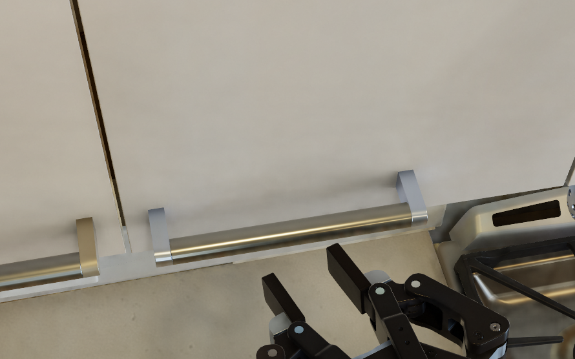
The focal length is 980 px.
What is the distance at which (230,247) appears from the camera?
0.59 m

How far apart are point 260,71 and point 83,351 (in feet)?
2.33

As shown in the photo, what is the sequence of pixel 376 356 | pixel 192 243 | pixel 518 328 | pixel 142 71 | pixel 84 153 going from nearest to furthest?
pixel 376 356
pixel 142 71
pixel 84 153
pixel 192 243
pixel 518 328

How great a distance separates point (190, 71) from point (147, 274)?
2.369 feet

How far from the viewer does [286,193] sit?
24.48 inches

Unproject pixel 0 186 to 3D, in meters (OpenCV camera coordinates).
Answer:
(-0.164, 0.004, 0.562)

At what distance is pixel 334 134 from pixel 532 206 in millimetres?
716

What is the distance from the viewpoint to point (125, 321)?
117.6cm

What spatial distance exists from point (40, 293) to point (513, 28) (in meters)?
0.81

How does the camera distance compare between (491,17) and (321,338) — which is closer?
(321,338)

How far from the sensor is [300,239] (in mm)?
601

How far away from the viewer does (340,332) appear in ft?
3.84

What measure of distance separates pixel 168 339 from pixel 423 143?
2.084 feet

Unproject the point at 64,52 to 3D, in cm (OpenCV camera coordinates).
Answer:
(-11.1, -6.3, 49.2)

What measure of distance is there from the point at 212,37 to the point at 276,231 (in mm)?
145

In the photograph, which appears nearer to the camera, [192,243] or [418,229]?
[192,243]

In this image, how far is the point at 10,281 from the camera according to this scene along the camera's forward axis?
0.58 metres

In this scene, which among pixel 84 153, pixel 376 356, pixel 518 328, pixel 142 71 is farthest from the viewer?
pixel 518 328

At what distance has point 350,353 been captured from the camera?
115.4 centimetres

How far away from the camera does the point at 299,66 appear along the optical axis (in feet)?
1.75

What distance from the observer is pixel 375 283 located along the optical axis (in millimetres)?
519

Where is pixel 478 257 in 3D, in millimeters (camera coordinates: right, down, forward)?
(230, 95, 1183)

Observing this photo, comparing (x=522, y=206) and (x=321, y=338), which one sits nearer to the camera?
(x=321, y=338)
